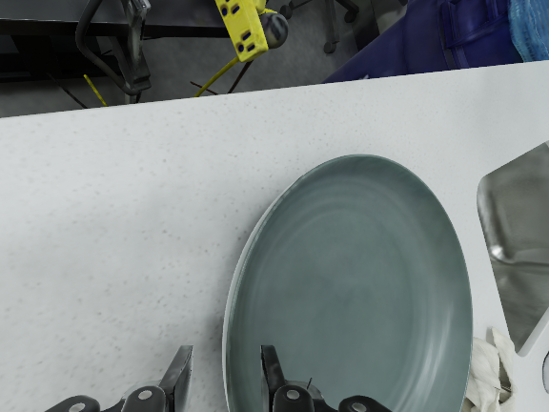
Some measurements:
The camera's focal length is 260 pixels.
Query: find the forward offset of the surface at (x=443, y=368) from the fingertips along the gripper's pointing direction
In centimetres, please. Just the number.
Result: 11.8
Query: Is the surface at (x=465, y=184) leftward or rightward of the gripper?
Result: right
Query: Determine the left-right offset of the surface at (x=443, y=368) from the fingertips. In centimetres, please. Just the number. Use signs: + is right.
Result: 19.4
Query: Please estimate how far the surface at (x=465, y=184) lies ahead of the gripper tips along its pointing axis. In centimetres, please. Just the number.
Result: 19.4
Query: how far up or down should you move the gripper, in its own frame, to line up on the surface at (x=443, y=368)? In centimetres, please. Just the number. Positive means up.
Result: -6.1
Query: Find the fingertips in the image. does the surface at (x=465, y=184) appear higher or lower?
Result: higher
